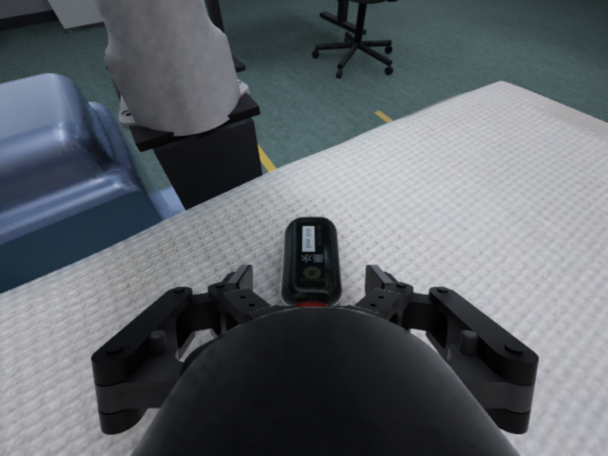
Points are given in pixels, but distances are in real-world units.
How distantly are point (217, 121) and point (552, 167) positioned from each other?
42.5 centimetres

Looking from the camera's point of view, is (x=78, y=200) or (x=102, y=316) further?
(x=78, y=200)

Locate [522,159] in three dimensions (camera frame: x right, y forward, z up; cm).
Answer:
(27.2, 34.0, 8.6)

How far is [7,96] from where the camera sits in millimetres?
374

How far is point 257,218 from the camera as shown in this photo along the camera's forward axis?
0.918ft

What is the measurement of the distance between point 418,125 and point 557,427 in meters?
0.34

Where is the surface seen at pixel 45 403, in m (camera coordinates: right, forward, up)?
(-0.177, 0.187, -0.120)

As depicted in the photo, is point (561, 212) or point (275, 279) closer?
point (275, 279)

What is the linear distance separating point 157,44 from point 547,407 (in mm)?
463

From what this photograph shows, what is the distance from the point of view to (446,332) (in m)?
0.13

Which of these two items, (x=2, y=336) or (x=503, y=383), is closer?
(x=503, y=383)

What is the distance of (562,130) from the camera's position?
37.5 centimetres

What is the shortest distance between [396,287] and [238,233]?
0.17m

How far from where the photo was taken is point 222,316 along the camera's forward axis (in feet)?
0.39

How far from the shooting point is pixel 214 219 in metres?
0.28

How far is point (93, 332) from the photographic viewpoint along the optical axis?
0.21 metres

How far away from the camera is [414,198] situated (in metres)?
0.30
